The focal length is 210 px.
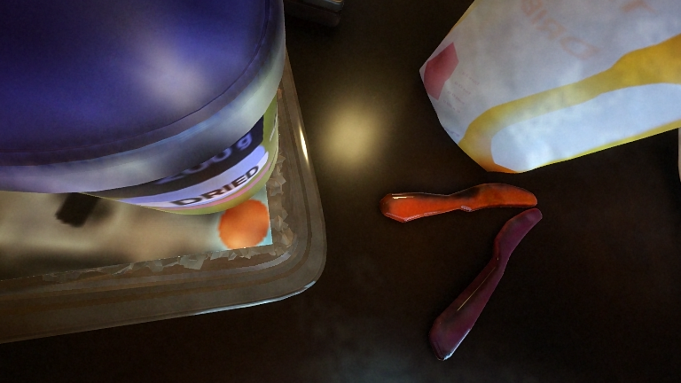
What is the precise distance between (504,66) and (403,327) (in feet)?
0.656

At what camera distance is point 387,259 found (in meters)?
0.167

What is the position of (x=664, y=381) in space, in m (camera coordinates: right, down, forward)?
(0.310, 0.182, 0.205)

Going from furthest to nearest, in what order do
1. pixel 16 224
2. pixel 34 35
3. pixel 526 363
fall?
pixel 526 363 > pixel 16 224 > pixel 34 35

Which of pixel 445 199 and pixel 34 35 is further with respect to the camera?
pixel 445 199

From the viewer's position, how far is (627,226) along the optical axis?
252mm

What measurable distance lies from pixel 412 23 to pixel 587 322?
35.4cm

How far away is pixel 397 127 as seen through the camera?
20.4 cm

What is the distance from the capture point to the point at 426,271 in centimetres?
17.3

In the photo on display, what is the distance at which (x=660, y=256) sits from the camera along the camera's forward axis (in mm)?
253

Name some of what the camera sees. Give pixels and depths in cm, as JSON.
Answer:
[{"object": "purple plastic knife", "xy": [446, 334], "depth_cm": 15.6}, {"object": "orange knife", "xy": [419, 207], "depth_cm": 17.6}]

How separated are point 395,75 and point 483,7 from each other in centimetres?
8.2

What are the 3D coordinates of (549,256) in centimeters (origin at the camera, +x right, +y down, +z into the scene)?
(20.4, 6.4, 21.0)

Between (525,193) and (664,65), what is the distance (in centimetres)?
13.6

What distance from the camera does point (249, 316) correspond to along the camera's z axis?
13.5 centimetres

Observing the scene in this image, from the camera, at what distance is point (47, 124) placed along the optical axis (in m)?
0.029

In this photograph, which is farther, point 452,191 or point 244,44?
point 452,191

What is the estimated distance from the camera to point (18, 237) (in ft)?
0.233
